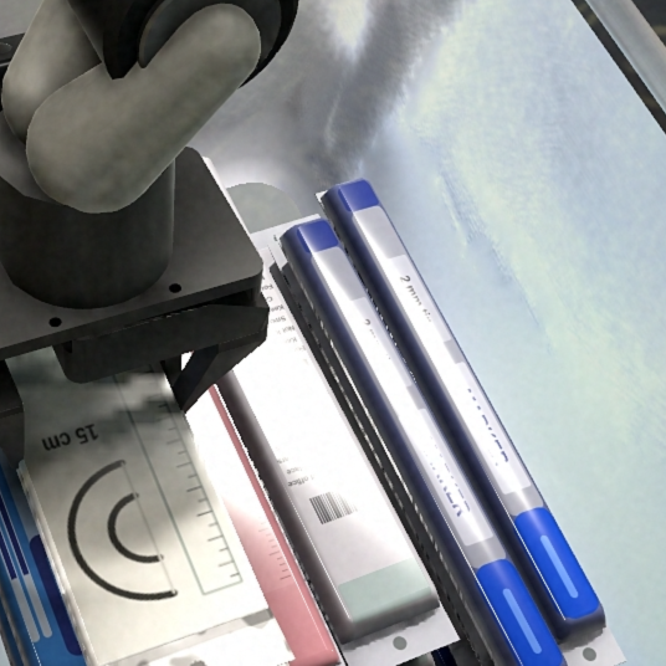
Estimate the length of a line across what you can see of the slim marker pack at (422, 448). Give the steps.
Real span ≈ 2.3 cm
Edge pixels: (392, 465), (444, 437)
Span in the image = √((444 - 392)² + (465 - 437)²) = 59 px
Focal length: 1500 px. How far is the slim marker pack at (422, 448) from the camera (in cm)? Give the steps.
Depth = focal length × real span / span in the image = 1500 × 2.3 / 59 = 58.5 cm
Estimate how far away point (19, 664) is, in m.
0.537
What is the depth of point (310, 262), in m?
0.622
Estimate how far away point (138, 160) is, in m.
0.418
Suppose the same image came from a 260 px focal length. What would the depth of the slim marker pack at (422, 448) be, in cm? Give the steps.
Depth = focal length × real span / span in the image = 260 × 2.3 / 59 = 10.1 cm
